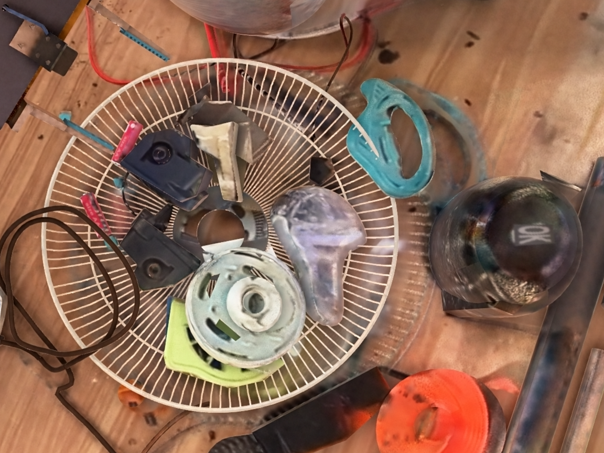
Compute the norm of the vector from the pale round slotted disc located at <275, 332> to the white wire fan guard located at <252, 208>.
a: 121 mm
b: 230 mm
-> a: 121 mm
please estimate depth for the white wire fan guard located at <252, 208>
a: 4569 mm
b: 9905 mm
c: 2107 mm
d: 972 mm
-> d: 972 mm
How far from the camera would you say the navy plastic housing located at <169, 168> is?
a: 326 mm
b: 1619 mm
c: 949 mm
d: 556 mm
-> c: 949 mm
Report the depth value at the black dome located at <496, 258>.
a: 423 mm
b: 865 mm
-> b: 865 mm
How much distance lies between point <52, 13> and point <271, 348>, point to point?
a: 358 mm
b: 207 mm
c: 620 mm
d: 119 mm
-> a: 358 mm
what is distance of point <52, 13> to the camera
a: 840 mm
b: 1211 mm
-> a: 840 mm
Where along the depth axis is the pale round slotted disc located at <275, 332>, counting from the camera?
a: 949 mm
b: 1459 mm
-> a: 949 mm
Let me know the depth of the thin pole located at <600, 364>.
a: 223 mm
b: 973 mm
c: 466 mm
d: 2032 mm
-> b: 973 mm
